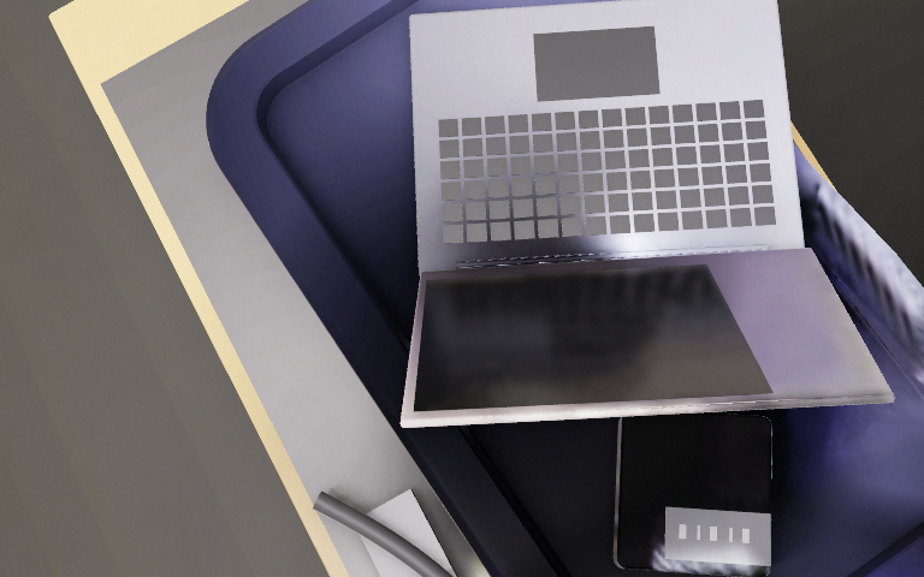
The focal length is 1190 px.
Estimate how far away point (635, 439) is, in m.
0.881
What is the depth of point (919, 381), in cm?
91.5
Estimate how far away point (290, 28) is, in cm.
99.8
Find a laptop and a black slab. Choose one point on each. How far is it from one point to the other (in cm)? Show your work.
Laptop: at (635, 146), depth ≈ 96.2 cm
Black slab: at (716, 499), depth ≈ 86.8 cm
Difference in the image plane ≈ 27.2 cm
Depth difference = 96.2 - 86.8 = 9.4 cm
Distance = √(difference in the image plane² + depth difference²) = √(27.2² + 9.4²) = 28.8 cm
